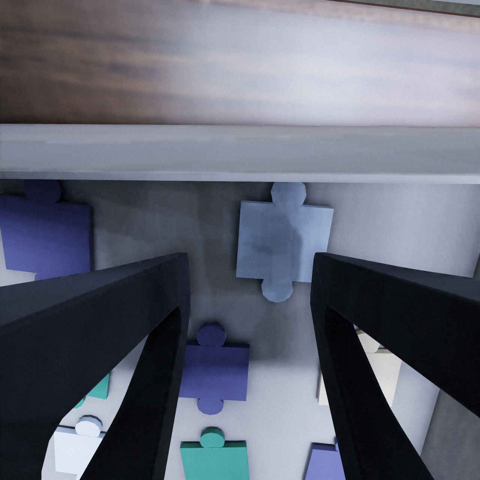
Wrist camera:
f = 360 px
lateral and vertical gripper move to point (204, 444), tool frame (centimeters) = 1.5 to the left and 7.5 down
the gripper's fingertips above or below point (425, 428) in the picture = above
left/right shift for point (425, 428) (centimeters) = 6.2 to the right
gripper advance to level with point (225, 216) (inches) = 0.6
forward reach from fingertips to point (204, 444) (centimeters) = 1.2
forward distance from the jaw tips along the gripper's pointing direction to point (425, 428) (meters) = 0.012
